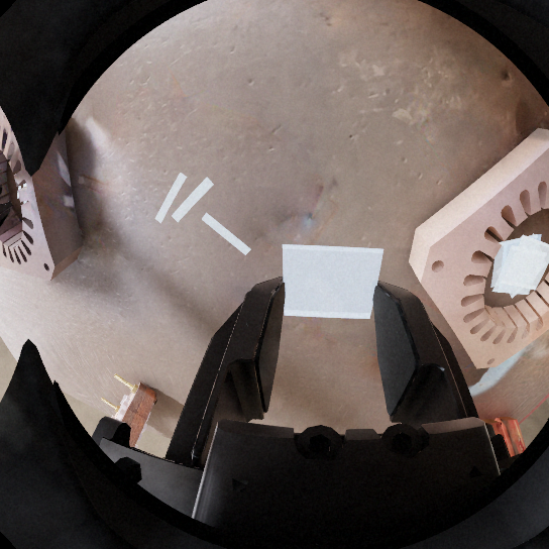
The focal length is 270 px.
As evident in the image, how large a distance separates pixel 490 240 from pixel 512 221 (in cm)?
1.7

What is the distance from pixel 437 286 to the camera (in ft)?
0.381

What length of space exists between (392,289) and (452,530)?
84mm

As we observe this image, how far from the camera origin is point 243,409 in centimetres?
6.6

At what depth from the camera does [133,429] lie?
0.202 m

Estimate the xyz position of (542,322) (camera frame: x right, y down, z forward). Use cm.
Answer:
(18.6, 3.4, 11.6)

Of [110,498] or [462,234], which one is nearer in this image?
[110,498]

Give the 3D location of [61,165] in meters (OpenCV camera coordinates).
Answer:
(-0.142, -0.071, 0.126)

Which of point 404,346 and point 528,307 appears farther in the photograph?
point 528,307

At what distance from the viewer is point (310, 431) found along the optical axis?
28 mm

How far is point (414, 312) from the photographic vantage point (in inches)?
2.60

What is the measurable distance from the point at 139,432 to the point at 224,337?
223mm

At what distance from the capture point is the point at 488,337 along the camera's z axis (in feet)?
0.421

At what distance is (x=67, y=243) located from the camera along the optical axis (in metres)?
0.148

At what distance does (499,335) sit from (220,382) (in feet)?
0.593

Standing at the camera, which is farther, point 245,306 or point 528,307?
point 528,307

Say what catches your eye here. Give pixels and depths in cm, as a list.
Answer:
- empty stator core (536, 173): 7.5 cm
- insulator sheet (331, 289): 10.0 cm
- white strip (224, 234): 14.3 cm

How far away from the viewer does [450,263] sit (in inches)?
4.28
